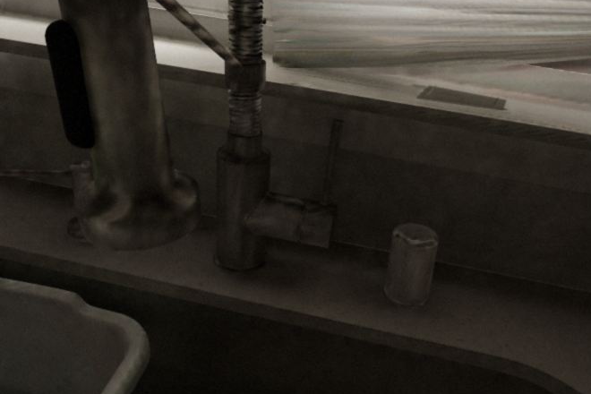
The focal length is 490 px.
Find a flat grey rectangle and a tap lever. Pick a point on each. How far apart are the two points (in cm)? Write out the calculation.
Flat grey rectangle: pixel (464, 98), depth ~ 46.5 cm
Tap lever: pixel (323, 214), depth ~ 43.8 cm
Difference across the image ~ 17.2 cm
Depth difference = 46.5 - 43.8 = 2.7 cm
Distance = sqrt(difference across the image**2 + depth difference**2) = sqrt(17.2**2 + 2.7**2) = 17.4 cm
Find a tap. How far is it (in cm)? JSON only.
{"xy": [120, 52], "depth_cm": 17.1}
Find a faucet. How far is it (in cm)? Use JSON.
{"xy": [247, 168], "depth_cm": 41.9}
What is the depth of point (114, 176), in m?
0.19
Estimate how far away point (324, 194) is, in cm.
44.2
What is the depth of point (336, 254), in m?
0.52
